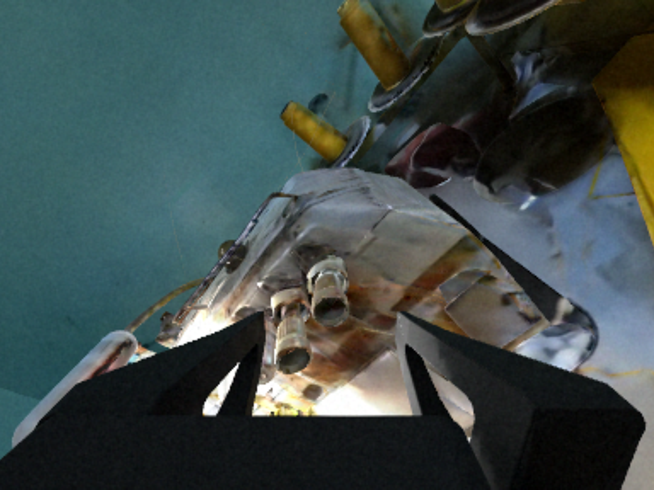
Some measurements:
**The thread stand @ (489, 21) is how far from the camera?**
196 millimeters

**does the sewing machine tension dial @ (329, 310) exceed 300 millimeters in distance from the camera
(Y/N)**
N

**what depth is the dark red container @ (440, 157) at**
404 millimeters

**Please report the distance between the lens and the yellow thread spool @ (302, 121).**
405 millimeters

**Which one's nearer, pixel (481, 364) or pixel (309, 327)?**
Pixel (481, 364)

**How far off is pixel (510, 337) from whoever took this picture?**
200 millimeters

